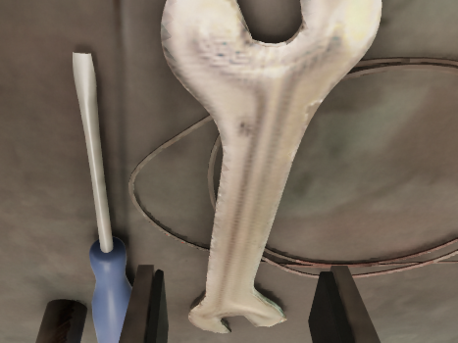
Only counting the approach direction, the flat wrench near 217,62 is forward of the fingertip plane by 0.024 metres.
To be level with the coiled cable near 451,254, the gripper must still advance 0.037 metres.
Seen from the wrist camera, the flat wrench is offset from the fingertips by 0.007 metres to the left.
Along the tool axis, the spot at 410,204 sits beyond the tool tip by 0.041 metres.
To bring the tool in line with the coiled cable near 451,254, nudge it right.
